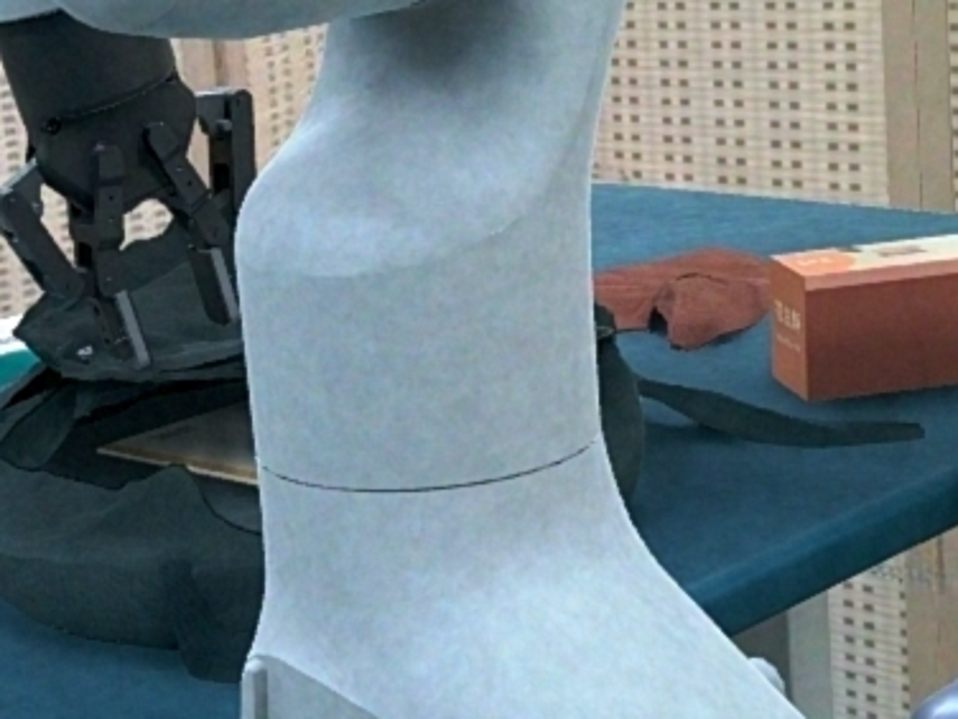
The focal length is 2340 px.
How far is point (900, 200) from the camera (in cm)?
215.7
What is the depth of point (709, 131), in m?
2.296
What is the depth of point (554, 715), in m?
0.670
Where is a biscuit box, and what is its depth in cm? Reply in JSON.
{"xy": [867, 340], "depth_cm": 125.1}
